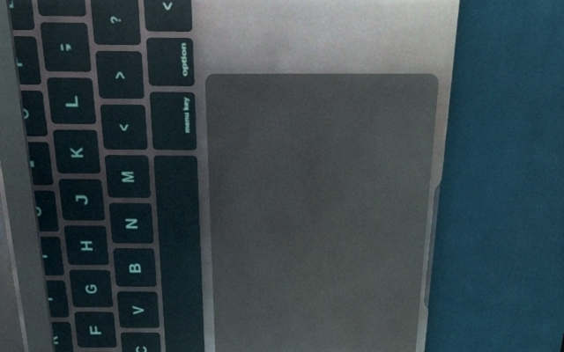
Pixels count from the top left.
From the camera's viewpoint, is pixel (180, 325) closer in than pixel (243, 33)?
no

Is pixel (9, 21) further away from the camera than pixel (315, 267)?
no

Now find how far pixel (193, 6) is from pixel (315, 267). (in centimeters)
10.9 centimetres

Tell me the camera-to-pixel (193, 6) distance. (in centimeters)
18.2 centimetres

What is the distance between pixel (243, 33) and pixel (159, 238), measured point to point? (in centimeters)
8.5 centimetres

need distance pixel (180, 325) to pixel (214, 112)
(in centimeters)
9.1 centimetres

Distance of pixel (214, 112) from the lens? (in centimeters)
19.2 centimetres

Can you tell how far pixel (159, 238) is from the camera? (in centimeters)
20.6 centimetres

